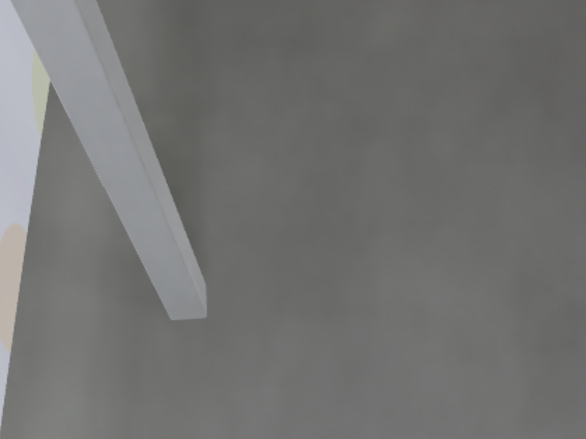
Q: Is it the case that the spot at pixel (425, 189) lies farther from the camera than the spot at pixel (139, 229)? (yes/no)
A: Yes.
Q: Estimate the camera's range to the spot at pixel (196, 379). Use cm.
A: Approx. 90.2 centimeters.
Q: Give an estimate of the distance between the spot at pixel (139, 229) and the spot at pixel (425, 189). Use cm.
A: Approx. 29.2 centimeters.
